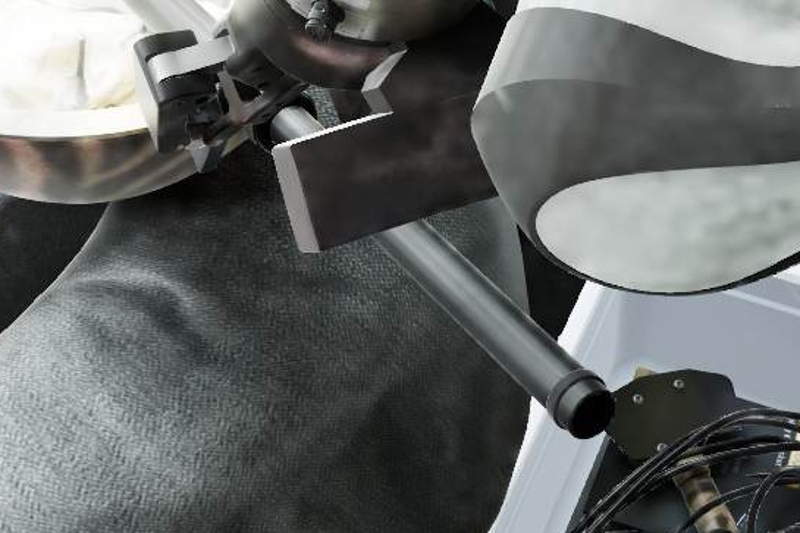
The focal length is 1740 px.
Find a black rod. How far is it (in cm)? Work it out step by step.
Location: (557, 392)
Edge pixels: (477, 343), (516, 304)
Span in the image = √((516 − 477)² + (343 − 304)²) = 55 px
Actual span ≈ 1.9 cm
Depth = focal length × actual span / span in the image = 1740 × 1.9 / 55 = 60.1 cm
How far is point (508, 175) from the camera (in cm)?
45.8
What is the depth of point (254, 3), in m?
0.599
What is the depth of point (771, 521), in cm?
118.6
